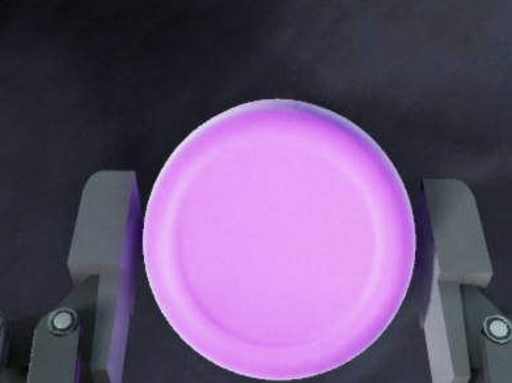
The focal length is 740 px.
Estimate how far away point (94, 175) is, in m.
0.129
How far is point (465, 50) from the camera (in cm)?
21.4
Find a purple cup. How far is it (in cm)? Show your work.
Location: (296, 198)
Edges: (181, 142), (377, 337)
Size in the image = √((377 - 181)² + (337 - 142)²) = 276 px
True size ≈ 4.3 cm
Depth = focal length × true size / size in the image = 740 × 4.3 / 276 = 11.5 cm
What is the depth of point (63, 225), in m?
0.209
